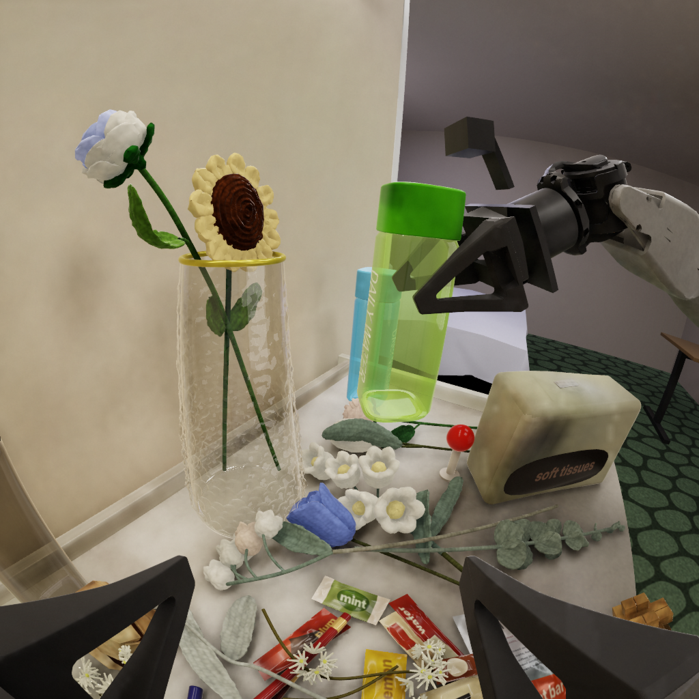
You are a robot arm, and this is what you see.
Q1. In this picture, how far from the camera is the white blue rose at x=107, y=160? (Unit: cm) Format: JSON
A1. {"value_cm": 12.5}

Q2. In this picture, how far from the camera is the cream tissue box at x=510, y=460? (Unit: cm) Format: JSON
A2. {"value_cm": 29.5}

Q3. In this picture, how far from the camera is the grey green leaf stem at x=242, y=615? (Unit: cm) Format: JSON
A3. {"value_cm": 18.9}

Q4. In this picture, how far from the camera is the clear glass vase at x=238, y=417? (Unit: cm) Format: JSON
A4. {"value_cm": 22.2}

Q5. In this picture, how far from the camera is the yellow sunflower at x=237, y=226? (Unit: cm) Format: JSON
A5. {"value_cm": 20.1}

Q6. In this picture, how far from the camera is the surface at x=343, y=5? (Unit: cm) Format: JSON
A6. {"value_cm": 33.5}

